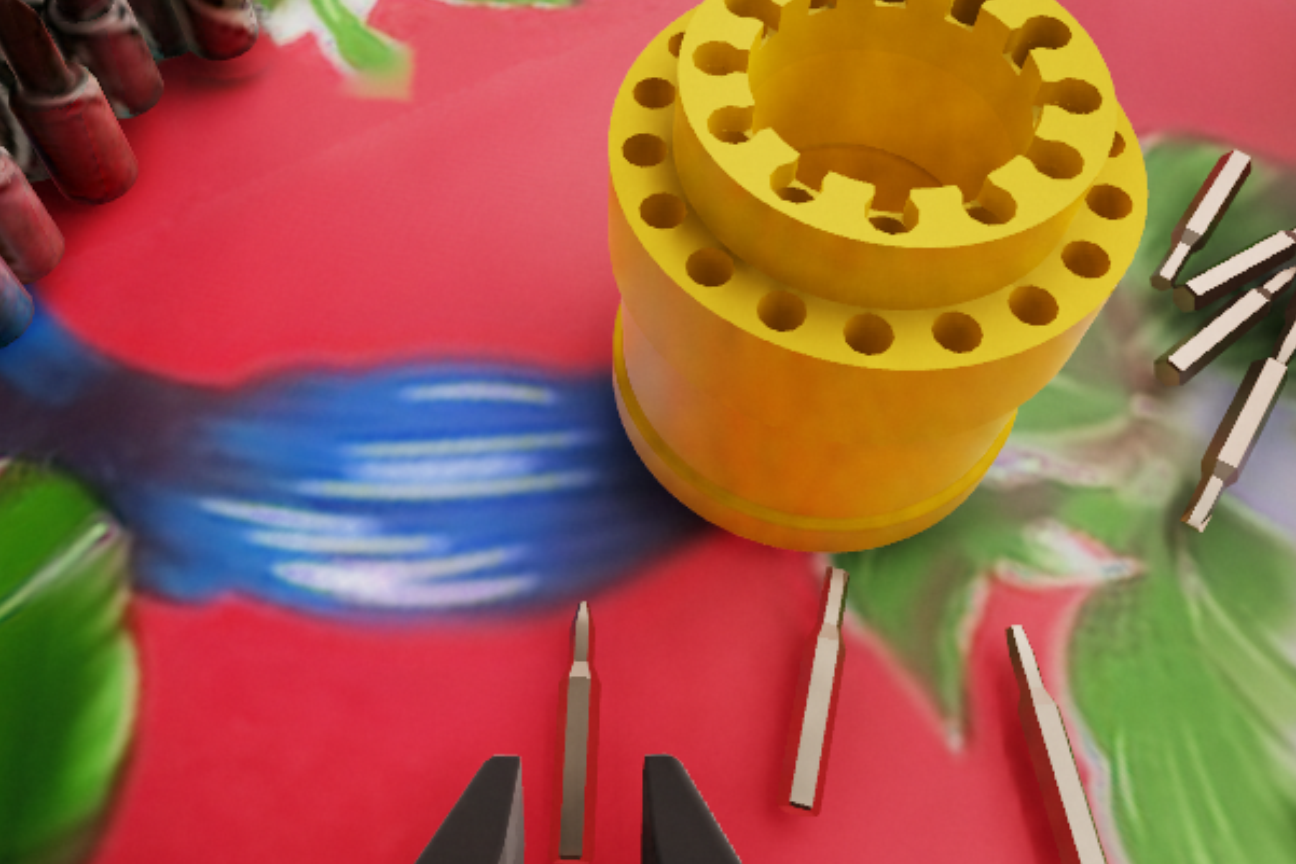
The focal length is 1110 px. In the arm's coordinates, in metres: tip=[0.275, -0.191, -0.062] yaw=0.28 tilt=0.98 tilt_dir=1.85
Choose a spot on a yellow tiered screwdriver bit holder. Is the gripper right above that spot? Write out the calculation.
Yellow tiered screwdriver bit holder: at (870, 121)
Spot straight below the gripper: (583, 812)
Offset right in the picture ≈ 0.031 m
Offset up in the picture ≈ 0.066 m
Picture right, in the arm's axes = (cos(yaw), sin(yaw)) = (cos(0.28), sin(0.28)) = (0.961, 0.276)
Picture up, in the arm's axes = (-sin(yaw), cos(yaw)) = (-0.276, 0.961)
Move = offset right · picture right + offset up · picture up = 0.031 · (0.961, 0.276) + 0.066 · (-0.276, 0.961) = (0.012, 0.072) m
Target = tip + move = (0.275, -0.191) + (0.012, 0.072) = (0.287, -0.119) m
Length of the move = √(0.012² + 0.072²) = 0.073 m
Lined up (within 0.02 m)? 0.073 ≥ 0.02, so no
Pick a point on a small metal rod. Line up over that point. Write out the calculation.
Small metal rod: at (1182, 367)
Spot straight below the gripper: (583, 812)
Offset right in the picture ≈ 0.074 m
Offset up in the picture ≈ 0.052 m
Picture right, in the arm's axes = (cos(yaw), sin(yaw)) = (cos(0.28), sin(0.28)) = (0.961, 0.276)
Picture up, in the arm's axes = (-sin(yaw), cos(yaw)) = (-0.276, 0.961)
Move = offset right · picture right + offset up · picture up = 0.074 · (0.961, 0.276) + 0.052 · (-0.276, 0.961) = (0.057, 0.070) m
Target = tip + move = (0.275, -0.191) + (0.057, 0.070) = (0.332, -0.121) m
Length of the move = √(0.057² + 0.070²) = 0.090 m
Lined up before the move (within 0.02 m)? 0.090 ≥ 0.02, so no
